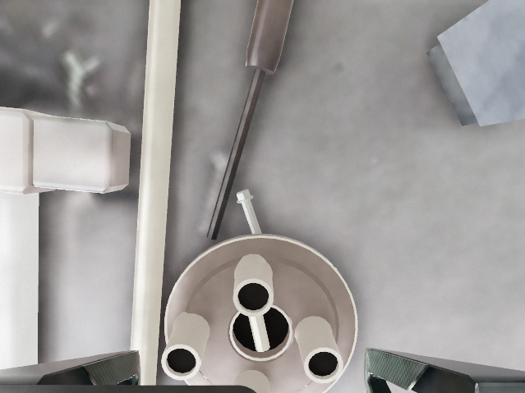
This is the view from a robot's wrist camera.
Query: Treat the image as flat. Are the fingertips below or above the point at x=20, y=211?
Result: The fingertips appear below the point at x=20, y=211 in the image.
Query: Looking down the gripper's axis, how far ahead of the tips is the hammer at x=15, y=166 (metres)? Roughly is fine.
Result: 0.01 metres.
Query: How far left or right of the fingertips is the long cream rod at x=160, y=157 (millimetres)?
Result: 41 millimetres left.
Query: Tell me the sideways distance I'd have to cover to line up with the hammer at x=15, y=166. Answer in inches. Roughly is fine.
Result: 4 inches left.
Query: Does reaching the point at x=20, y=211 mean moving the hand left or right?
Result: Left.
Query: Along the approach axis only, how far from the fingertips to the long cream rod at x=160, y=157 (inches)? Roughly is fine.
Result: 1 inch.
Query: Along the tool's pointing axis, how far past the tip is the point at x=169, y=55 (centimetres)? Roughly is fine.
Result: 3 centimetres.
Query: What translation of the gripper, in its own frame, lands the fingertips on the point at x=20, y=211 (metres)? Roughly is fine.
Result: It's 0.10 metres left, 0.06 metres up and 0.02 metres forward.
